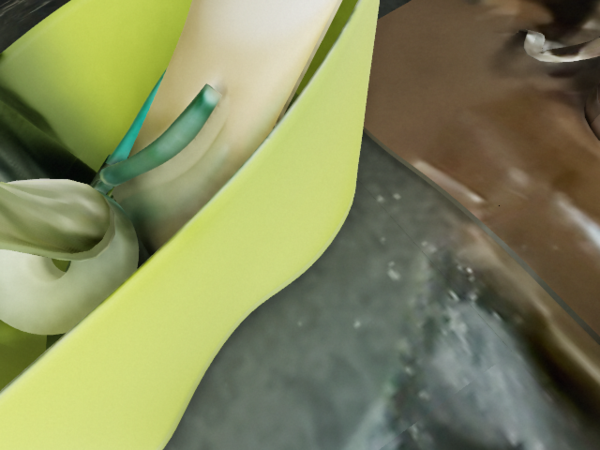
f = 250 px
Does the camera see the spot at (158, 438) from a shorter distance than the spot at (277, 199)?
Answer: No
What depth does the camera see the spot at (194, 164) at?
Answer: 16.0cm
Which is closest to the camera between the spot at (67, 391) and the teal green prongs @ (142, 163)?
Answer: The spot at (67, 391)
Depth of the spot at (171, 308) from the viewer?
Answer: 10.2cm
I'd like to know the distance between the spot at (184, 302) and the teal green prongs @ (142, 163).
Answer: 10.2cm
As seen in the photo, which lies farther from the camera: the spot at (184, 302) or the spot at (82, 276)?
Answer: The spot at (82, 276)
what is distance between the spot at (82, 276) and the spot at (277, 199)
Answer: 14.2cm
